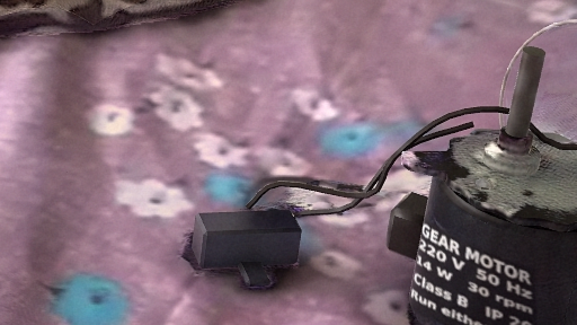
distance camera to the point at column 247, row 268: 487 millimeters
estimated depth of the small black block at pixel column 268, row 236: 489 millimeters
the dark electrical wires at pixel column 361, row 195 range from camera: 487 millimeters
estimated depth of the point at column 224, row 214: 493 millimeters
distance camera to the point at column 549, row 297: 447 millimeters
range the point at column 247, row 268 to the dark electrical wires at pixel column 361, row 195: 42 millimeters
